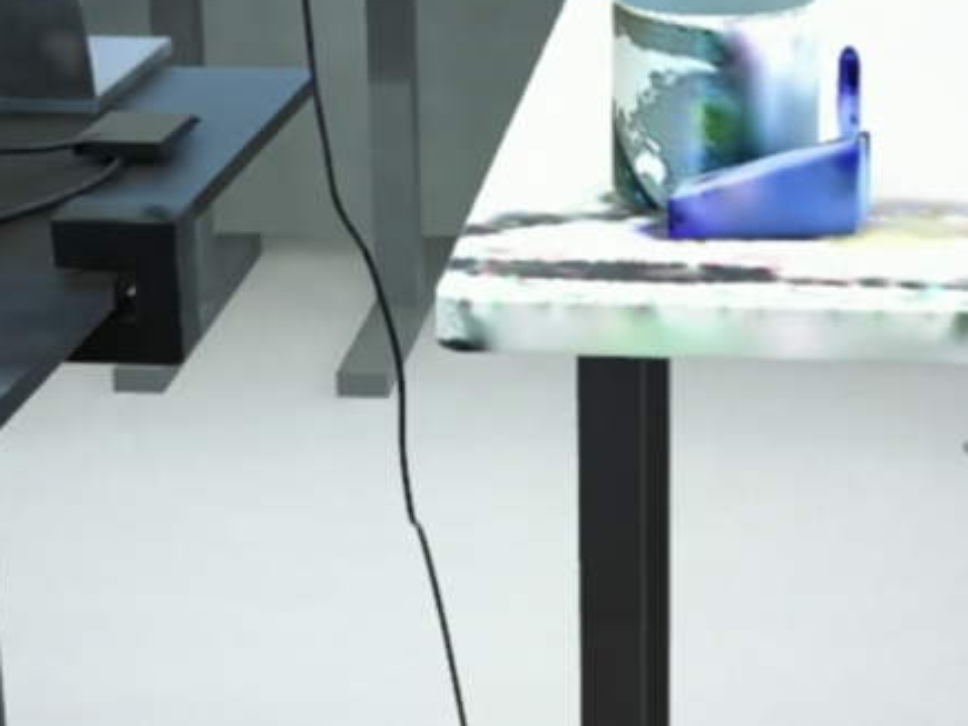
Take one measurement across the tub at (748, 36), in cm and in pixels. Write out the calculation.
True size ≈ 10.8 cm
Opposite edges: (611, 93), (820, 93)
Apparent size = 820 - 611 = 209 px
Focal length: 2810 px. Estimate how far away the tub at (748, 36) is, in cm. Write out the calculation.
Distance from the camera = focal length · true size / apparent size = 2810 · 10.8 / 209 = 145.2 cm
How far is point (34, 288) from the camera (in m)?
1.608
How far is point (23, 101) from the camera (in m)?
2.012
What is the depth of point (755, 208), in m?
1.397
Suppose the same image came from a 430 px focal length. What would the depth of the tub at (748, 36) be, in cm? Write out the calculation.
Distance from the camera = focal length · true size / apparent size = 430 · 10.8 / 209 = 22.2 cm
